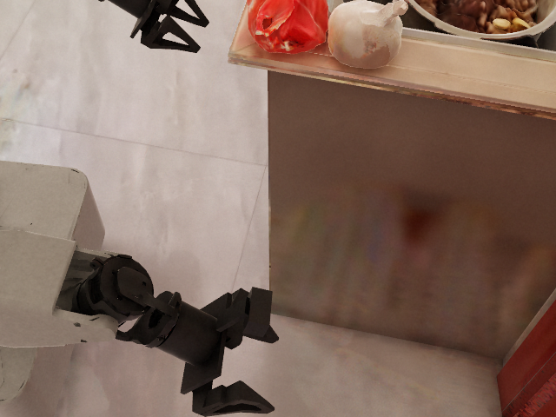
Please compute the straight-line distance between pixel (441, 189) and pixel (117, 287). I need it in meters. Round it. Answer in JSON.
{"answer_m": 0.56}
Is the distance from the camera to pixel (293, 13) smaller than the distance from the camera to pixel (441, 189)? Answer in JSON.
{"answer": true}
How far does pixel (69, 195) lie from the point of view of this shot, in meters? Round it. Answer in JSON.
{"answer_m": 1.41}
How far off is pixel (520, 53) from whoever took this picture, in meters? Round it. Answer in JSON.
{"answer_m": 0.88}
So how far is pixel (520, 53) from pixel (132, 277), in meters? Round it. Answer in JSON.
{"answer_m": 0.55}
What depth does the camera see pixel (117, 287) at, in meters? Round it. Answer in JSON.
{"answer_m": 0.69}
